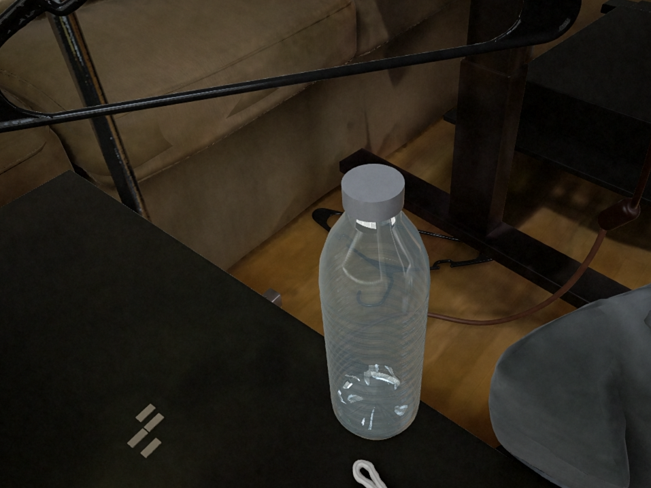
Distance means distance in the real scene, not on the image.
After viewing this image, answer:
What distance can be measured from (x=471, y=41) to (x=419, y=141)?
0.626 meters

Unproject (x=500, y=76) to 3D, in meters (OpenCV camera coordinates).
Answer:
(0.246, -0.236, 0.811)

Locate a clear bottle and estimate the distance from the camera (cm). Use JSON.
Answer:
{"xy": [383, 278], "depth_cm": 27.8}

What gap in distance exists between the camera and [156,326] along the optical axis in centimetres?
47.3

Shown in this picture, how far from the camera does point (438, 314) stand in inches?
40.47

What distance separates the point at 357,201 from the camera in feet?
0.854

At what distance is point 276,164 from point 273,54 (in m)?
0.240

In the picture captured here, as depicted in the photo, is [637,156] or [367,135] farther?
[367,135]

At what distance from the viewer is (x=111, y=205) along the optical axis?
0.596 m

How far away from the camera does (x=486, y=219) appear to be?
992 millimetres

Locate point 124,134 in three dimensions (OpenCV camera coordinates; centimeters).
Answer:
(-26.9, -14.7, 76.7)

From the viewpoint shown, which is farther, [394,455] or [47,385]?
[47,385]

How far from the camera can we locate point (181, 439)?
0.397 m

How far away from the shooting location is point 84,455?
0.393 meters

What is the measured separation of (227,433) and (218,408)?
0.021 metres

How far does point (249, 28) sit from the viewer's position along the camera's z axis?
35.94 inches

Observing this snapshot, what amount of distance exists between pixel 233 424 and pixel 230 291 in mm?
128

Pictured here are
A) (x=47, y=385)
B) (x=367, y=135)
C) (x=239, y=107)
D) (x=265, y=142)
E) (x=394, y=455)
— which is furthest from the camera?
(x=367, y=135)

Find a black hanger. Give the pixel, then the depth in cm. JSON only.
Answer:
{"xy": [552, 13], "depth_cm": 36.6}
